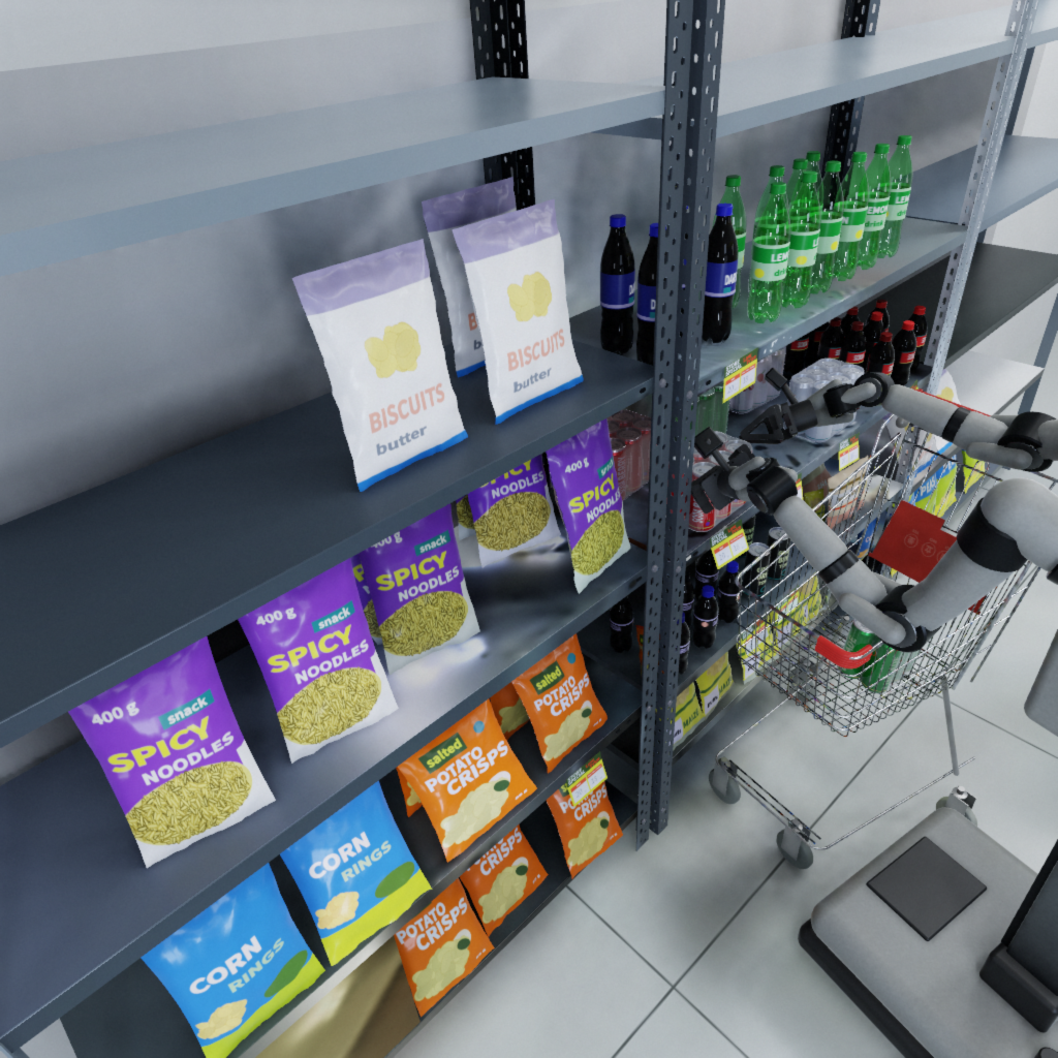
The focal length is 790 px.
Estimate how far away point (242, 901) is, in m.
1.146
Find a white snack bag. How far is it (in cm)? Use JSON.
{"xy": [400, 327], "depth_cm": 98.7}
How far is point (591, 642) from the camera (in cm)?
191.4
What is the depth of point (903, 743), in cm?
222.4
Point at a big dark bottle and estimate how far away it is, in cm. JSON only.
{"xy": [620, 294], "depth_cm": 136.9}
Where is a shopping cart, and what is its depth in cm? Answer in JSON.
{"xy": [726, 787], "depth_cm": 205.6}
